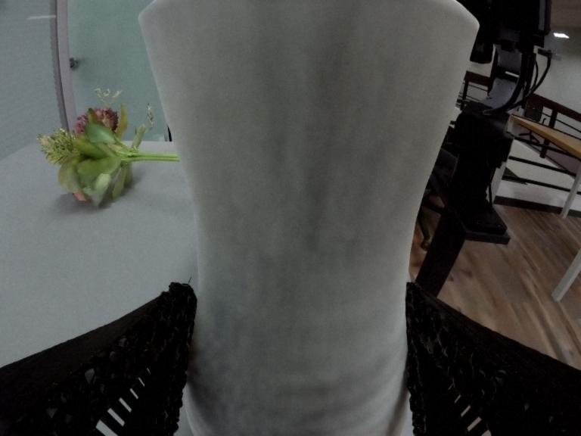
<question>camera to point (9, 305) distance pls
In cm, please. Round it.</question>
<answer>approximately 19 centimeters</answer>
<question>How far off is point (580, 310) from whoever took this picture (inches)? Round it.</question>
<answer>approximately 40 inches</answer>
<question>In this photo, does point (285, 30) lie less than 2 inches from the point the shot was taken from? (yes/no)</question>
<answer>yes</answer>
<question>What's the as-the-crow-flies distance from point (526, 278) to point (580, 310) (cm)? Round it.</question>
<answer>approximately 45 centimeters</answer>
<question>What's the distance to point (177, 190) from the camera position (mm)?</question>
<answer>approximately 405 millimeters</answer>
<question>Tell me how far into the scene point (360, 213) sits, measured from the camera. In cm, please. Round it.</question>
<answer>approximately 4 centimeters</answer>
